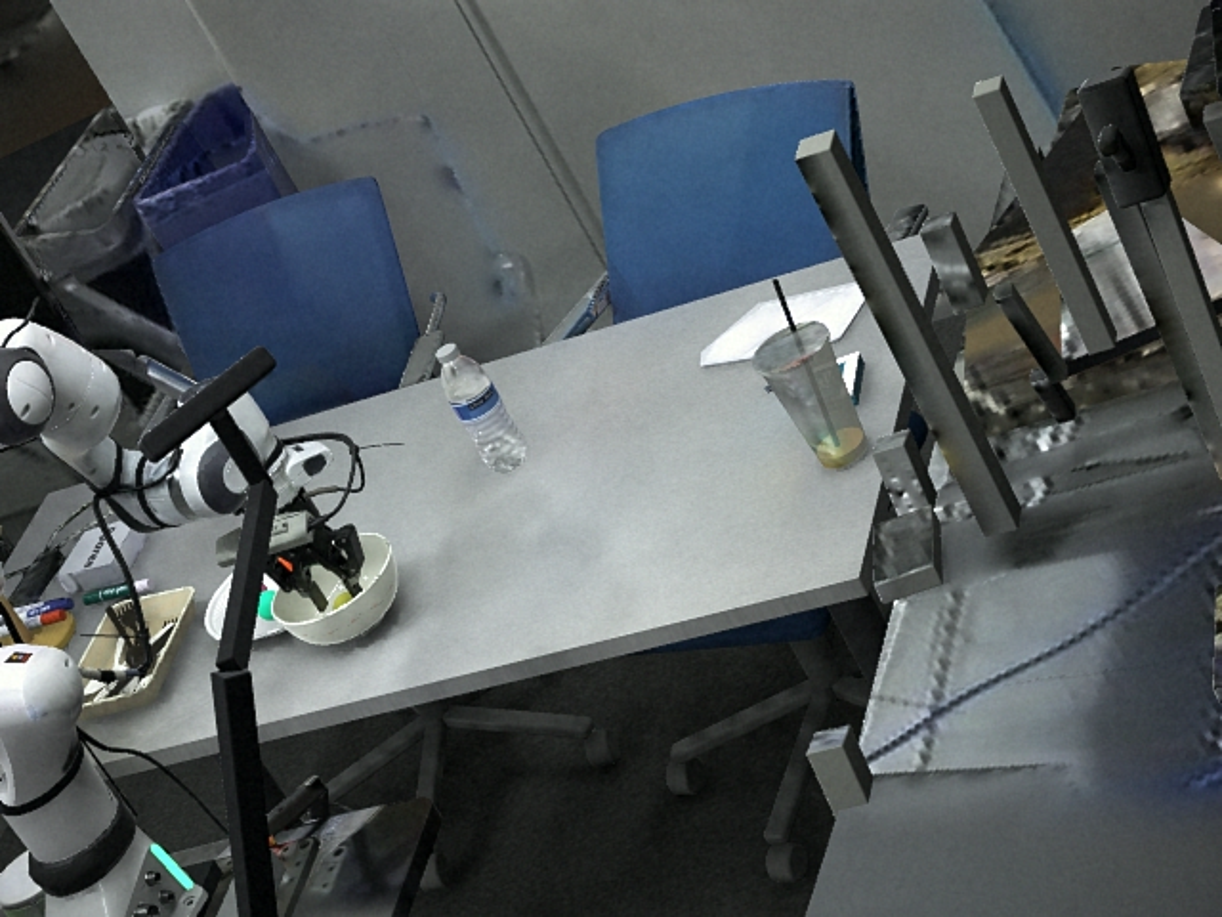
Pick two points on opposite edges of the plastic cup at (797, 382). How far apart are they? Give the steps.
Real span ≈ 8.5 cm
Edge pixels: (777, 397), (835, 355)
Span in pixels = √((835 − 777)² + (397 − 355)²) = 72 px
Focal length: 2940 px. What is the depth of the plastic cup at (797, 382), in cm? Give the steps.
Depth = focal length × real span / span in pixels = 2940 × 8.5 / 72 = 347.1 cm
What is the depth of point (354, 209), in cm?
466.8
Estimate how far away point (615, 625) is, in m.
3.50
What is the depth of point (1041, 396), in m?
3.21
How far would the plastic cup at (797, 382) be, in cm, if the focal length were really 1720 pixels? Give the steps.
Depth = focal length × real span / span in pixels = 1720 × 8.5 / 72 = 203.1 cm
